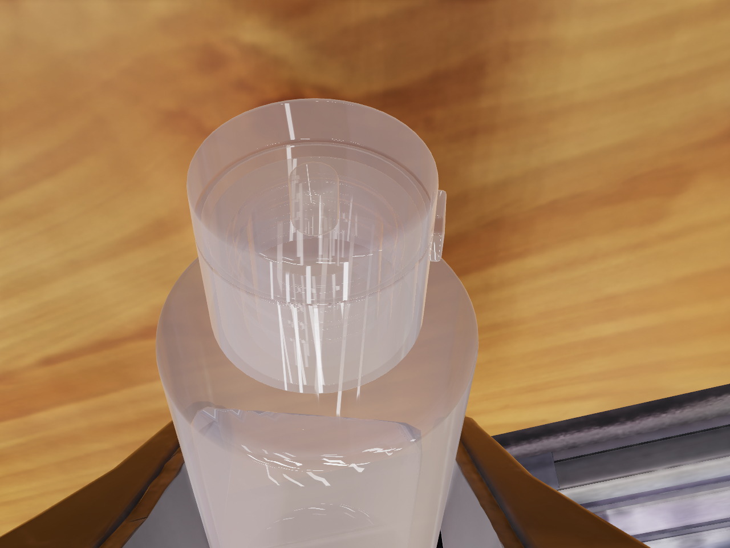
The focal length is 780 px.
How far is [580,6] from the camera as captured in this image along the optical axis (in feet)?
0.385

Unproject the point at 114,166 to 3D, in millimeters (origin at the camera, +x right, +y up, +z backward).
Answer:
(-44, 19, -136)

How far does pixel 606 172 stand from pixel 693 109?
0.018 metres

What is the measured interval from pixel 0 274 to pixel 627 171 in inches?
4.80

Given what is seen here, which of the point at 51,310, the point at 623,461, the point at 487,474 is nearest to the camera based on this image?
the point at 487,474

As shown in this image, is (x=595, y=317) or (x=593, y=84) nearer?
(x=593, y=84)

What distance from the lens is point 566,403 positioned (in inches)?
7.80

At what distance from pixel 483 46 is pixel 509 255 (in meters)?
0.049

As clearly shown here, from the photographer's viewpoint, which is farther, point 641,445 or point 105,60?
point 641,445

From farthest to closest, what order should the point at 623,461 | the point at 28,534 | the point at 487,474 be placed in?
the point at 623,461
the point at 487,474
the point at 28,534

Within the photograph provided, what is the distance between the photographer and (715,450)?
224 millimetres

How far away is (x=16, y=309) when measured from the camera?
16.3 cm

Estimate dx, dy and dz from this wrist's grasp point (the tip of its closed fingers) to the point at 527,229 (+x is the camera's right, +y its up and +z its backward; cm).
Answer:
(3.9, 3.2, -1.1)

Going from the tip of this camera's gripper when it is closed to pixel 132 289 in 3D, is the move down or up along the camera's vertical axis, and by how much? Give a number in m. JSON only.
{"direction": "up", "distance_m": 0.020}

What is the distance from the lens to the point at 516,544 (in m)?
0.085

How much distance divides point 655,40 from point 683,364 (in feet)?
0.304

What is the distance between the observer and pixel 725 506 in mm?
243

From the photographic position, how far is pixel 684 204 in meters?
0.149

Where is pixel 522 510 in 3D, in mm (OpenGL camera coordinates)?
(19, -28, -94)

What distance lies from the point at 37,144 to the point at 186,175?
0.025 m

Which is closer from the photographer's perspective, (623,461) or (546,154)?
(546,154)

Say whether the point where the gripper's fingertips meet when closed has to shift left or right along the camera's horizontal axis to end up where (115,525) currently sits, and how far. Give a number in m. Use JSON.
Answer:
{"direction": "left", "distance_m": 0.021}

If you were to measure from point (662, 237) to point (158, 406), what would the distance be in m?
0.122

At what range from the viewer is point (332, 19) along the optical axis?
0.117 meters

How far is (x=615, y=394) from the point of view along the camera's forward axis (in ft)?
0.643

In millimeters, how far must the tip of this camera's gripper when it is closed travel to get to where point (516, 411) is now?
76

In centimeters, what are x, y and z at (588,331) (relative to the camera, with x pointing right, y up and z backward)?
(5.1, -1.3, -17.7)
